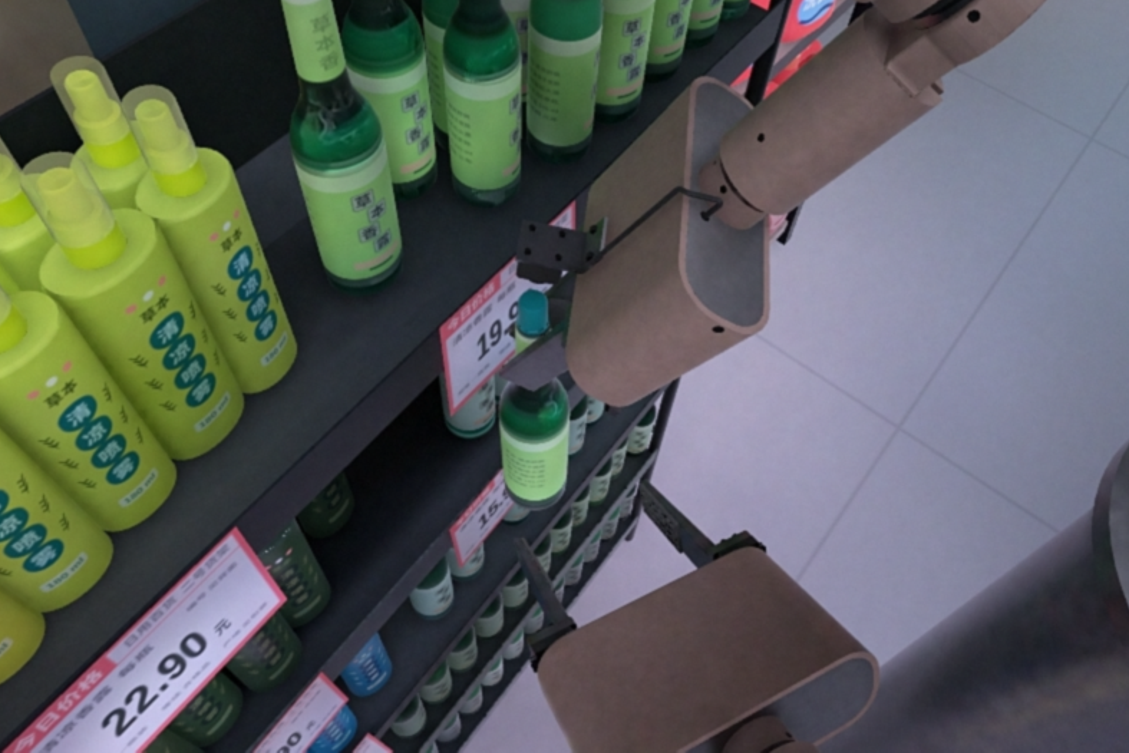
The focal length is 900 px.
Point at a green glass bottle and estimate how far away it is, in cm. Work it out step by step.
Location: (545, 462)
Endpoints: (501, 443), (567, 443)
Size in pixels = 567 - 501 = 66 px
Real size ≈ 4.7 cm
Depth = focal length * real size / size in pixels = 900 * 4.7 / 66 = 64.1 cm
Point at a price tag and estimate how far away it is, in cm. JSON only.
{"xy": [237, 593], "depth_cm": 51.3}
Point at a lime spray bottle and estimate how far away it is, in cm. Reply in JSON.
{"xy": [6, 494], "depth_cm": 39.1}
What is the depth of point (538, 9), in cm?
57.2
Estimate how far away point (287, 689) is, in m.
0.73
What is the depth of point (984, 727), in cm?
49.5
